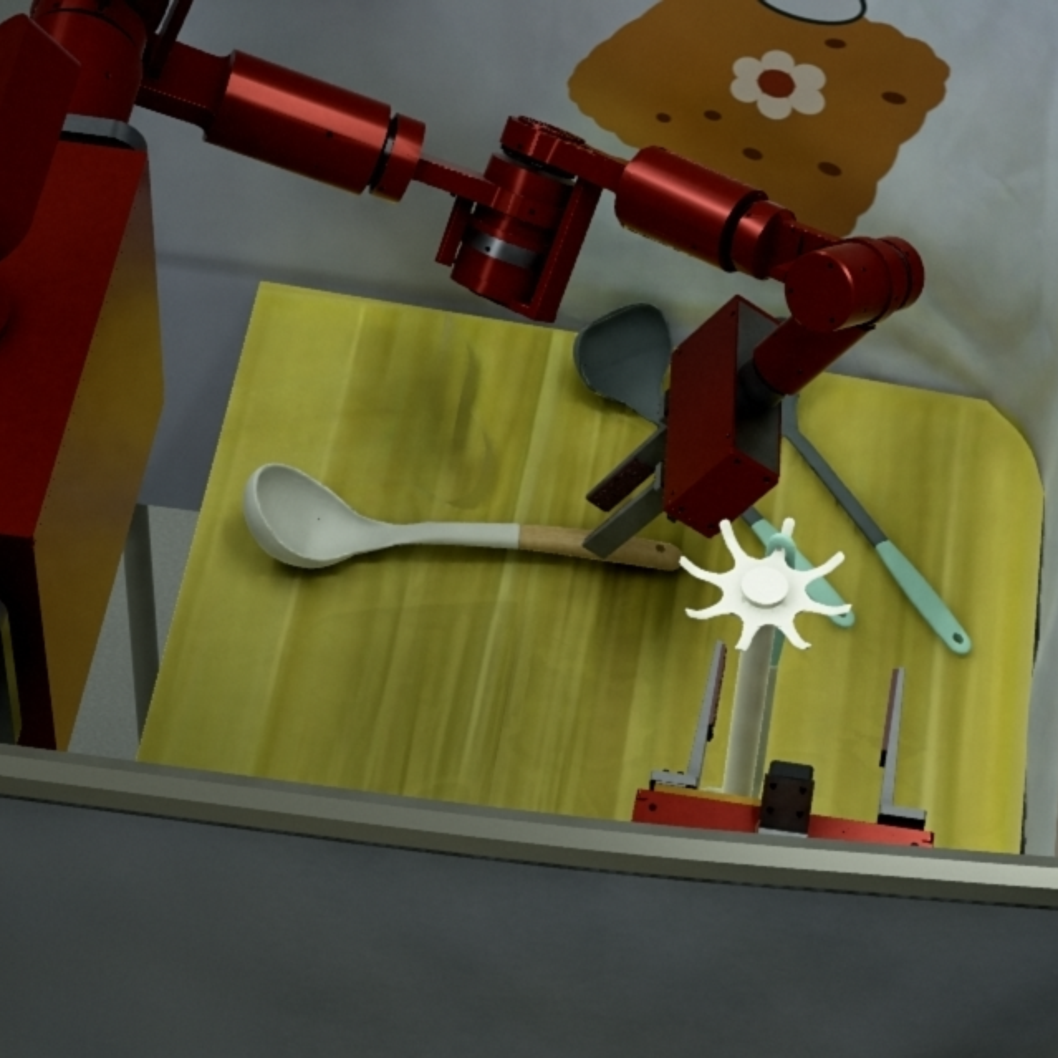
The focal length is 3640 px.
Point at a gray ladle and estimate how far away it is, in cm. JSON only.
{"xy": [623, 341], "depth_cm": 278.3}
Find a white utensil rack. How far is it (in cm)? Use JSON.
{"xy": [757, 581], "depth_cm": 213.7}
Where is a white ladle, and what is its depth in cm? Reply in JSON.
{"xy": [317, 514], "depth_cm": 266.3}
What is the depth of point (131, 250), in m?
2.169
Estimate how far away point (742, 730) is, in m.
2.233
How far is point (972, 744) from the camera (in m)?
2.594
